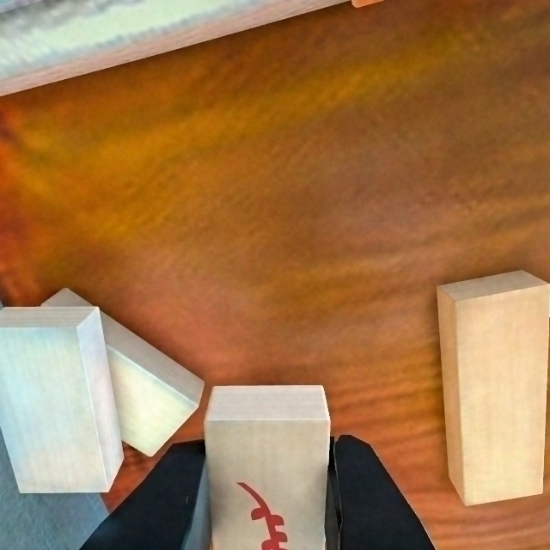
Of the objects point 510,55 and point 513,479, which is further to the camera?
point 513,479

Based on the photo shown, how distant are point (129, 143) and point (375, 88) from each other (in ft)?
0.253

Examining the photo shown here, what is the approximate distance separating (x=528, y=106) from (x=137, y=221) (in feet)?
0.421

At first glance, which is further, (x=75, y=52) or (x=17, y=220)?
(x=17, y=220)

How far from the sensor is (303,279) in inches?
5.34

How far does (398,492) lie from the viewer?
0.269ft

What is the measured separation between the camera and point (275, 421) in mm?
89

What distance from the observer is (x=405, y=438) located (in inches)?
6.27

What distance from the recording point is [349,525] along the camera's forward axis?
0.074 metres

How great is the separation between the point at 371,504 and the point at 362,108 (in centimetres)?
10.6

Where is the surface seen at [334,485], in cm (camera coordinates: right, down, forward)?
(1.3, 4.6, 8.4)

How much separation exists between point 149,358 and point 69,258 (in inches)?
1.73

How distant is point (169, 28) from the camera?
0.296ft

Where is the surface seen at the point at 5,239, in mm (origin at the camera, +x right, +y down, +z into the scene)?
(-90, -12, 129)

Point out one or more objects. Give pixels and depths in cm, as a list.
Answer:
- rectangular block (41, 388): 11.3 cm

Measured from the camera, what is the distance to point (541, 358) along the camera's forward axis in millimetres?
131

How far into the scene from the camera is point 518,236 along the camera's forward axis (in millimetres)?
132

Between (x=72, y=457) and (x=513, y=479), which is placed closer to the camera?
(x=72, y=457)
